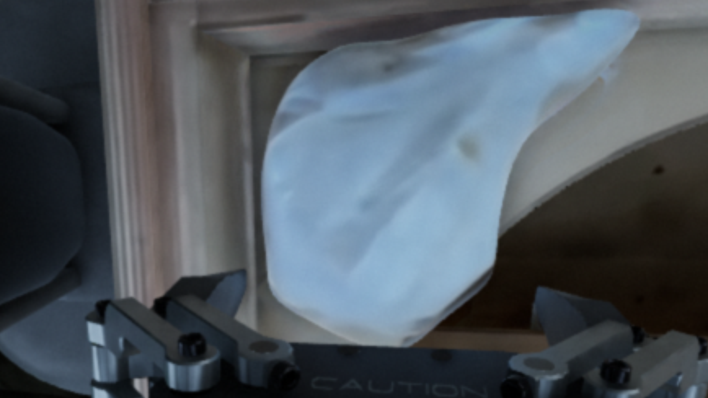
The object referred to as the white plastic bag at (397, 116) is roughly 13.6 cm long.
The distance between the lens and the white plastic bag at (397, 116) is 22.9 cm.
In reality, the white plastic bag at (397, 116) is 9.0 cm wide.
